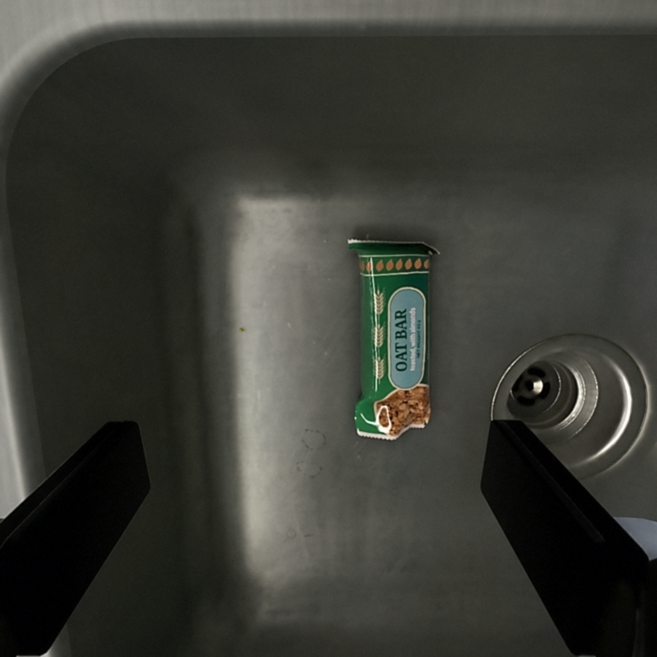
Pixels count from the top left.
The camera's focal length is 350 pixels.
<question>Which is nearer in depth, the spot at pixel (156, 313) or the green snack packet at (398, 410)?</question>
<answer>the spot at pixel (156, 313)</answer>
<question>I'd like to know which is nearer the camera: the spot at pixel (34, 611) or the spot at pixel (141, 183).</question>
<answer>the spot at pixel (34, 611)</answer>
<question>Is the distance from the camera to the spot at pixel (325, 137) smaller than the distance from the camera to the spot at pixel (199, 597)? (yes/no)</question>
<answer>yes</answer>
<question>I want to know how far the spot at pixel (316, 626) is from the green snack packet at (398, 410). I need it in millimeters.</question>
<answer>around 176 millimetres</answer>
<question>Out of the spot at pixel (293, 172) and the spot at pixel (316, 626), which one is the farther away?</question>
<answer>the spot at pixel (316, 626)</answer>
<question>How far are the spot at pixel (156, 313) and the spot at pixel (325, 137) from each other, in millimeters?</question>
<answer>around 136 millimetres</answer>
